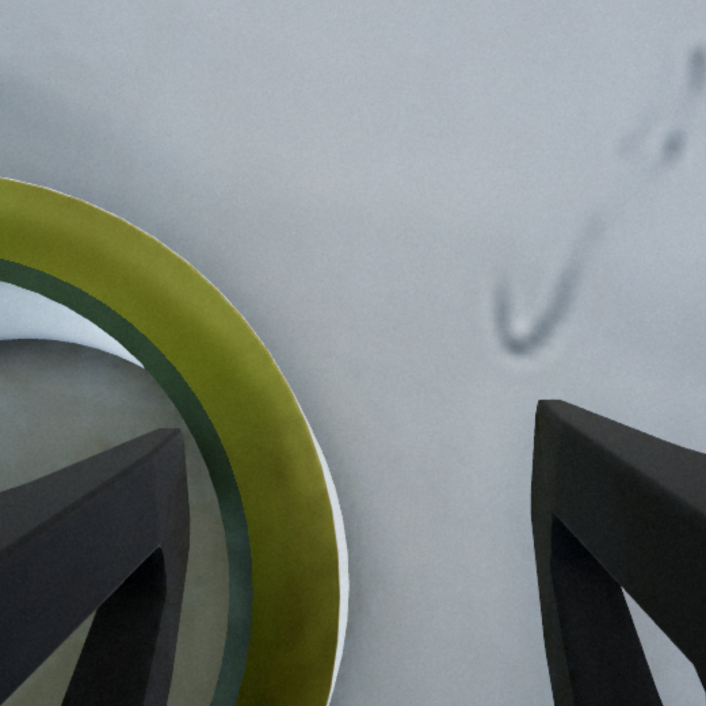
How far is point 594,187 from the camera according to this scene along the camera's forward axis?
0.19 metres

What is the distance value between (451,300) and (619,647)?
0.289 feet

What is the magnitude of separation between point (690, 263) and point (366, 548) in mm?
69

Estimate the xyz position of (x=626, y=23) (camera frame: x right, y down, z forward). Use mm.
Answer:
(46, -56, 198)

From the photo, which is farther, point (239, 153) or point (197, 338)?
point (239, 153)

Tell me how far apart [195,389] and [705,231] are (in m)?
0.10

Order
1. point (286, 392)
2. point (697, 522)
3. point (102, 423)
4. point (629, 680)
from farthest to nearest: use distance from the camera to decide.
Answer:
point (102, 423) → point (286, 392) → point (629, 680) → point (697, 522)

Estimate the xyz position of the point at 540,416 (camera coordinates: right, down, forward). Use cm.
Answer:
(2.0, 0.7, 12.4)

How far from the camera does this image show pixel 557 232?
0.631ft

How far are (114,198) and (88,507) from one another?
111mm

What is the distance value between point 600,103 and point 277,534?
0.10 metres

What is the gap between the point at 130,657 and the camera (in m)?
0.11

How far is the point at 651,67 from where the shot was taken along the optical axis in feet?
0.65

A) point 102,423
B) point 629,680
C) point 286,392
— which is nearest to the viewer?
point 629,680

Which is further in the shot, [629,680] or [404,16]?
[404,16]

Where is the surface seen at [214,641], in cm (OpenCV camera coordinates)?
(-2.1, 4.4, 18.3)

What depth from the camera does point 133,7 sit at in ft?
0.66

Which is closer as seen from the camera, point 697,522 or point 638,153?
point 697,522

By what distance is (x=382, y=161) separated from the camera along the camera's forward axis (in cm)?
19.5

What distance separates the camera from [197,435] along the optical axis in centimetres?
14.0

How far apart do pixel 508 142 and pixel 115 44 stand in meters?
0.07

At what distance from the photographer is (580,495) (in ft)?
0.34

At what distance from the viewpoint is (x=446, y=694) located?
18.1 centimetres
